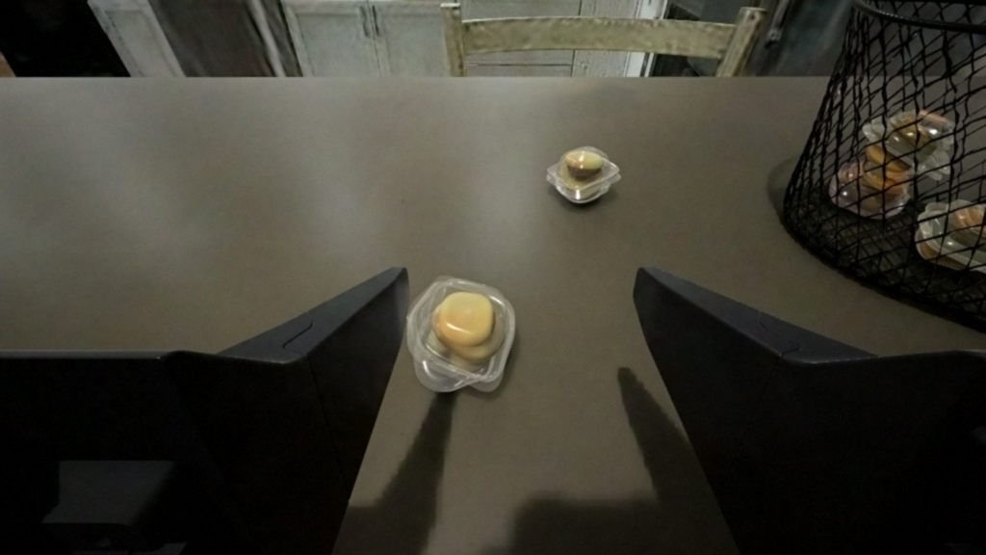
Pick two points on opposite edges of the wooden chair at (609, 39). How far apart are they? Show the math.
Real size ≈ 43.9 cm
Edge pixels: (444, 39), (755, 39)
Size in the image = 755 - 444 = 311 px
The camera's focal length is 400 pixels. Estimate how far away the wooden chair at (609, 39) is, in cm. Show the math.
Distance from the camera = focal length * real size / size in the image = 400 * 43.9 / 311 = 56.5 cm
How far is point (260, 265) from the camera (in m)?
0.211
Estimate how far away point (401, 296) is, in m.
0.104
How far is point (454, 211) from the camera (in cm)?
25.0
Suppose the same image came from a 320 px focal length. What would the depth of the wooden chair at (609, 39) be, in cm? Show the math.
Distance from the camera = focal length * real size / size in the image = 320 * 43.9 / 311 = 45.2 cm
